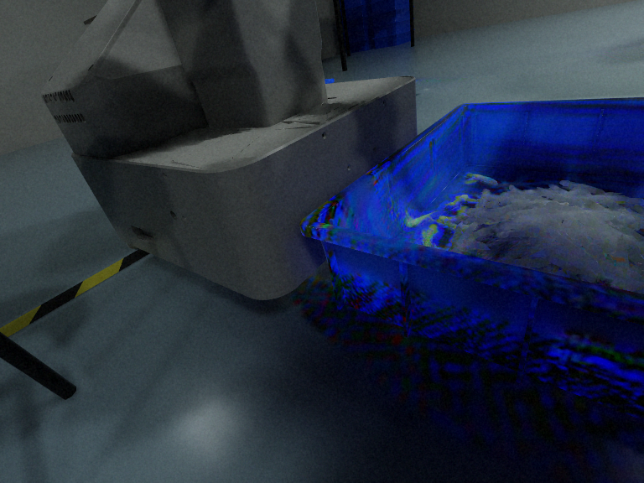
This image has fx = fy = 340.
Comparing the spot at (x=153, y=128) with the spot at (x=623, y=155), the nearer to the camera is the spot at (x=153, y=128).
The range from the camera to the spot at (x=96, y=180) is 59.9 cm.
In camera coordinates, the spot at (x=427, y=160) has a depth of 67.4 cm.
